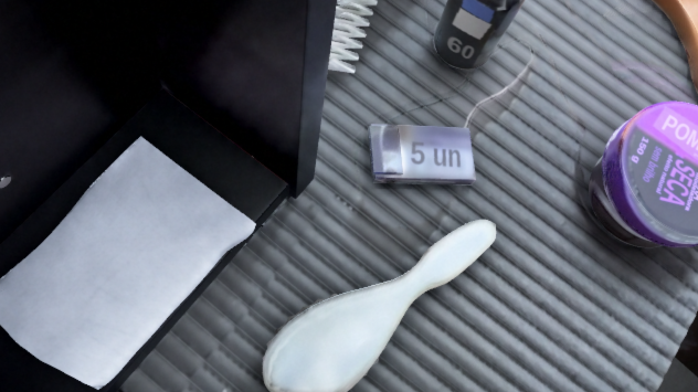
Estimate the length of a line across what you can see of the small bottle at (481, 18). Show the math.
True size ~ 3.5 cm
Endpoints: (447, 1), (506, 30)
Size in the image = sqrt((506 - 447)**2 + (30 - 1)**2) = 66 px
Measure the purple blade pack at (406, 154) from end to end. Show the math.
True size ~ 5.7 cm
Endpoints: (369, 153), (472, 156)
Size in the image = sqrt((472 - 369)**2 + (156 - 153)**2) = 103 px
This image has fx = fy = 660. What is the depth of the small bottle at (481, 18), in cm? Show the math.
Depth = focal length * true size / size in the image = 660 * 3.5 / 66 = 35.0 cm
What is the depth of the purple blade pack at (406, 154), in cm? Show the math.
Depth = focal length * true size / size in the image = 660 * 5.7 / 103 = 36.5 cm
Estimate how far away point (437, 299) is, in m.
0.342
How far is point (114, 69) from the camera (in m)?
0.289
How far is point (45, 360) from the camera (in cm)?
28.8
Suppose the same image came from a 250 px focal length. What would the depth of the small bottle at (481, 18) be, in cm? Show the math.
Depth = focal length * true size / size in the image = 250 * 3.5 / 66 = 13.3 cm
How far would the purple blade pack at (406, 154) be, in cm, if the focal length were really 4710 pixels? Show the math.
Depth = focal length * true size / size in the image = 4710 * 5.7 / 103 = 260.7 cm
